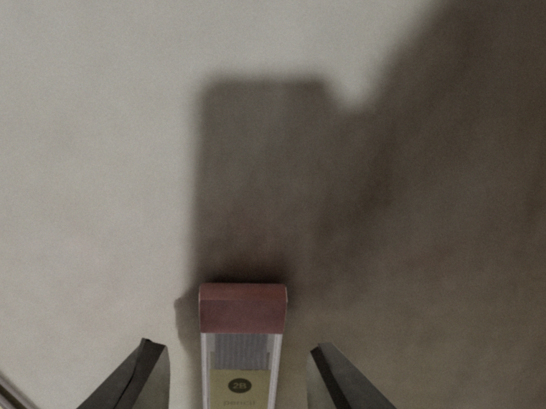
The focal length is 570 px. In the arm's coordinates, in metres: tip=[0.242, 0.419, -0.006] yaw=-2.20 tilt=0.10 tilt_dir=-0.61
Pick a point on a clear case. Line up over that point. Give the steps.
Clear case: at (235, 341)
Where the gripper would land: (234, 302)
Gap right in the picture: about -0.001 m
Gap up in the picture: about -0.013 m
Picture right, in the arm's axes = (cos(yaw), sin(yaw)) = (cos(-2.20), sin(-2.20)) = (-0.589, -0.808)
Picture up, in the arm's axes = (-sin(yaw), cos(yaw)) = (0.808, -0.589)
Move = gap right * picture right + gap up * picture up = -0.001 * (-0.589, -0.808) + (-0.013) * (0.808, -0.589) = (-0.010, 0.008) m
Goal = tip + move = (0.242, 0.419) + (-0.010, 0.008) = (0.232, 0.427) m
Length of the move = sqrt((-0.010)^2 + 0.008^2) = 0.013 m
Lined up before moving (within 0.02 m)? 0.013 < 0.02, so yes
